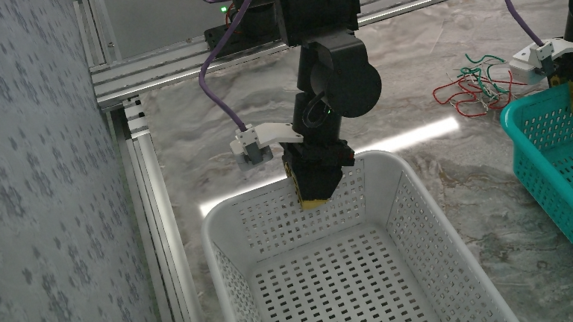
camera range to the white basket near (221, 253) - 59 centimeters
the teal basket near (523, 110) distance to camera - 68 centimeters
distance from camera to the surface at (69, 253) - 43 centimeters
more distant: the surface at (323, 70) or the surface at (470, 141) - the surface at (470, 141)
lens-to-surface at (436, 182) distance - 74 centimeters
depth of the surface at (190, 180) - 77 centimeters
